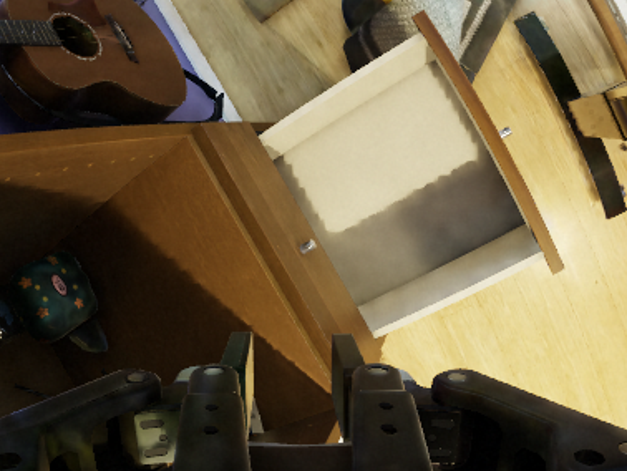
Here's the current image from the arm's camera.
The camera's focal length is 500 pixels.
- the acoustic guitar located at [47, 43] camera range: 72.0 cm
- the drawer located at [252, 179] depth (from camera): 55.5 cm
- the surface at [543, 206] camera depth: 142.7 cm
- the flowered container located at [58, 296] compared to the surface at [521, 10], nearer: The flowered container located at [58, 296]
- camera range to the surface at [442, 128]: 75.5 cm
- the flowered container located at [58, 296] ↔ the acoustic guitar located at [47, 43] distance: 46.5 cm
